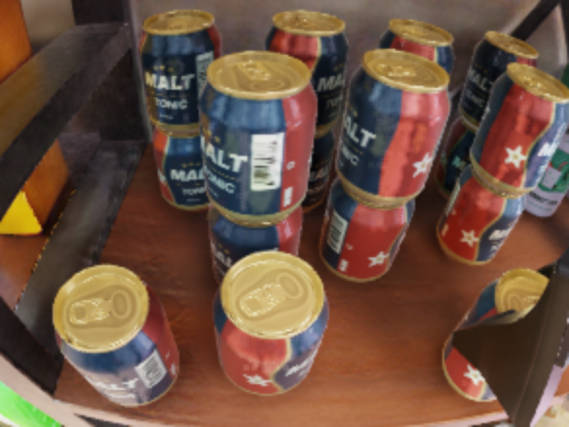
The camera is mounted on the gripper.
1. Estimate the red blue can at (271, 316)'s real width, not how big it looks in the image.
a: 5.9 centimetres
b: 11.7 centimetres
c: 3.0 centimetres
a
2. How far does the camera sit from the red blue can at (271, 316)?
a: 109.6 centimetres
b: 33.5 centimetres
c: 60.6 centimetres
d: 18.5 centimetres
d
